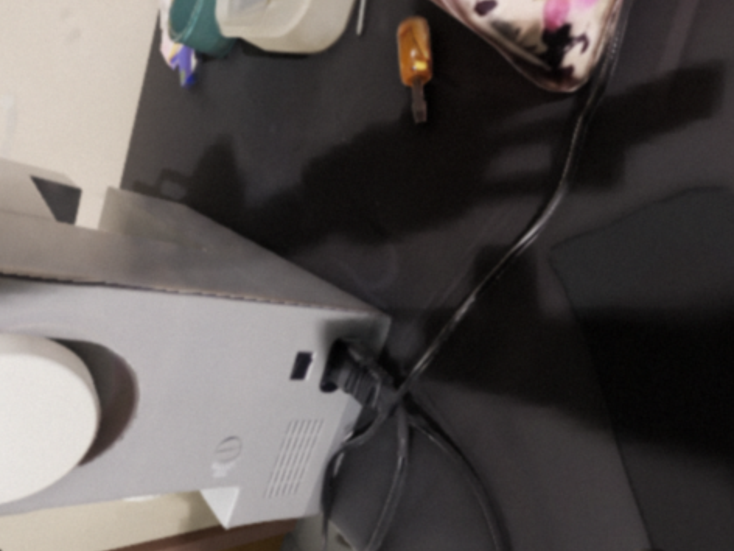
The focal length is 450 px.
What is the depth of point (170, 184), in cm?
69.4
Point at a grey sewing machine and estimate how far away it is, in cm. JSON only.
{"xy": [153, 374], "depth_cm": 23.3}
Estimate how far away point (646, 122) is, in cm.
21.8
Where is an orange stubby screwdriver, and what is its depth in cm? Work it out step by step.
Position in the image: (414, 39)
Opposite edges: (411, 17), (420, 124)
Size in pixels = sqrt((420 - 411)**2 + (124 - 17)**2) = 107 px
Real size ~ 7.5 cm
Distance from the camera = focal length * real size / size in pixels = 450 * 7.5 / 107 = 31.5 cm
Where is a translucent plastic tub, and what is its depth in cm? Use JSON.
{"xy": [307, 11], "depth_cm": 37.4}
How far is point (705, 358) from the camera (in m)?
0.189
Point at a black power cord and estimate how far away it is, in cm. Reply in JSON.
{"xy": [347, 375], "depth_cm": 29.2}
